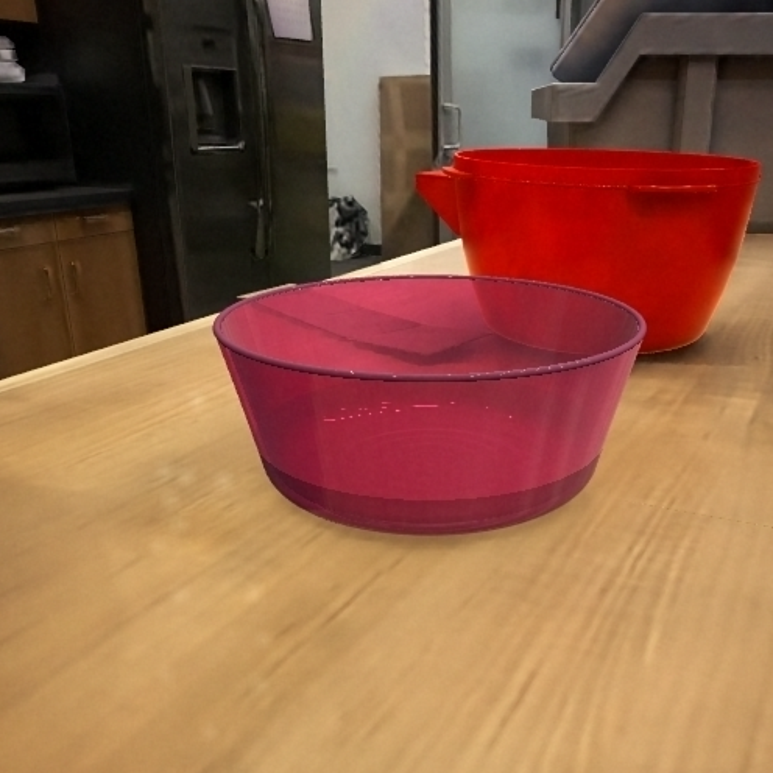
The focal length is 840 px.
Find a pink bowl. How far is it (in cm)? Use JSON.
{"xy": [483, 377], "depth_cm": 18.3}
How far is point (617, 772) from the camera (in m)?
0.141
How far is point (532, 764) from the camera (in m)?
0.142
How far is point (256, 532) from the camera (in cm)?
21.9
